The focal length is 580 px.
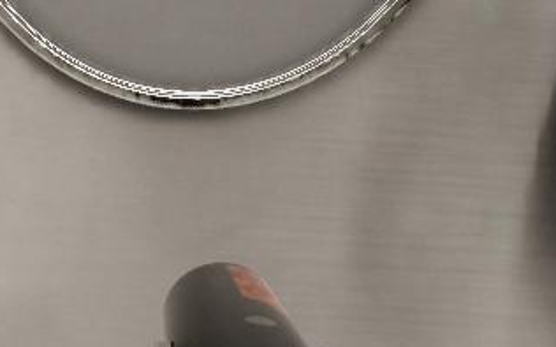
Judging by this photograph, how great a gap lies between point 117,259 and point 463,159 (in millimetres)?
184

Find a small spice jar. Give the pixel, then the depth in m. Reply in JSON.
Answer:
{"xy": [222, 298], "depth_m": 0.164}

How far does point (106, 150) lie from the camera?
285mm

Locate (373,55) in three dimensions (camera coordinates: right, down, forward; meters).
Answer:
(0.042, -0.055, 0.307)

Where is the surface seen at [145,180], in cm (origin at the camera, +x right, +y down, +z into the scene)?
(-6.8, 0.3, 29.2)

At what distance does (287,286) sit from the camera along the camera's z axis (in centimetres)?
31.7

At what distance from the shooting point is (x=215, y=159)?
0.298 meters

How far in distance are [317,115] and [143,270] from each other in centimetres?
11.9

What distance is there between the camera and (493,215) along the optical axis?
1.096ft

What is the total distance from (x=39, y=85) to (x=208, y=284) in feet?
0.510

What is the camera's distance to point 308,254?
12.46 inches

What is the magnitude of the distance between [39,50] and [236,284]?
0.520ft

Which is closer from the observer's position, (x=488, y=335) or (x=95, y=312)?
(x=95, y=312)

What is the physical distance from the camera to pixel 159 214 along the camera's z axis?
29.6 centimetres

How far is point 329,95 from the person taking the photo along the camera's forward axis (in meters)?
0.305

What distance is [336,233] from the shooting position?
318 millimetres
